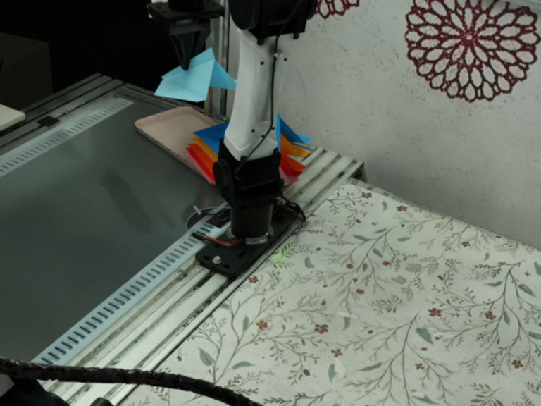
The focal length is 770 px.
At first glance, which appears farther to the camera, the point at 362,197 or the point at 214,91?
the point at 214,91

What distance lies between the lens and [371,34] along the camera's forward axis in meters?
1.26

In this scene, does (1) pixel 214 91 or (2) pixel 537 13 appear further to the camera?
(1) pixel 214 91

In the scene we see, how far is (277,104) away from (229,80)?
152mm

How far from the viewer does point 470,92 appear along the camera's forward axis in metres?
1.22

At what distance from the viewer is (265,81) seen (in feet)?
3.22

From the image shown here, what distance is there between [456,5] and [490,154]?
0.25 meters

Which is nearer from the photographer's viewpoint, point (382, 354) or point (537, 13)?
point (382, 354)

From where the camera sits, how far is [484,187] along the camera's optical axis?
4.189 feet

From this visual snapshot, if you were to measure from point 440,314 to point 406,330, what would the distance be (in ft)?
0.21

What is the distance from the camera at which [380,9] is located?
4.027 feet

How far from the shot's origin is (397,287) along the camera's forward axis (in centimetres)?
108.8

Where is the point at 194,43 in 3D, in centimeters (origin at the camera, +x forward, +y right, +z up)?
(117.0, -11.5, 24.3)

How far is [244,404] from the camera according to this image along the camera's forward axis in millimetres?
533

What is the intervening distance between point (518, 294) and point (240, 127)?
1.508 feet

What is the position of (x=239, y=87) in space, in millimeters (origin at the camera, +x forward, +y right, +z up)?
(1018, -41, 153)

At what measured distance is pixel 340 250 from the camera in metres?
1.15
